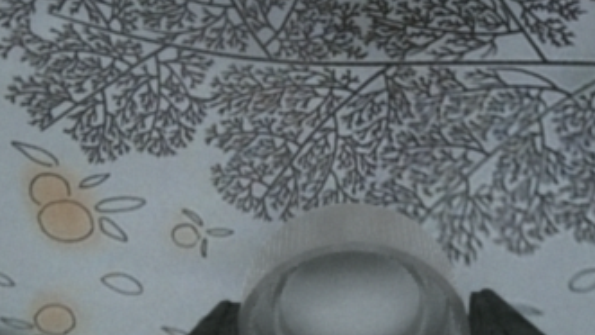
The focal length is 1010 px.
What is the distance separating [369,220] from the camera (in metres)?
0.14

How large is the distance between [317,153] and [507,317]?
0.285 ft

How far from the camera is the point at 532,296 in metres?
0.21

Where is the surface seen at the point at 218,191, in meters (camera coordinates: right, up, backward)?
(-0.016, -0.005, -0.207)

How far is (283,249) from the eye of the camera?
136mm

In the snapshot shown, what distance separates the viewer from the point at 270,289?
5.80 inches

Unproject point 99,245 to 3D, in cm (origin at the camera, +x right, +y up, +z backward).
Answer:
(-4.1, -1.6, -21.2)

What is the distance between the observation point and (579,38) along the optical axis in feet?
0.63

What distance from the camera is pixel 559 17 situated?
190 mm

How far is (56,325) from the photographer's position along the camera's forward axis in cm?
22.1

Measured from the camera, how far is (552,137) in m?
0.20

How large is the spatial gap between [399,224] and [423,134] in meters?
0.06

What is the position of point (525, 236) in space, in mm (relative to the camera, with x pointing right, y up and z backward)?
(47, -14, -209)

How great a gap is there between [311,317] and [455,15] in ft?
0.23

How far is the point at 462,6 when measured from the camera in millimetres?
190
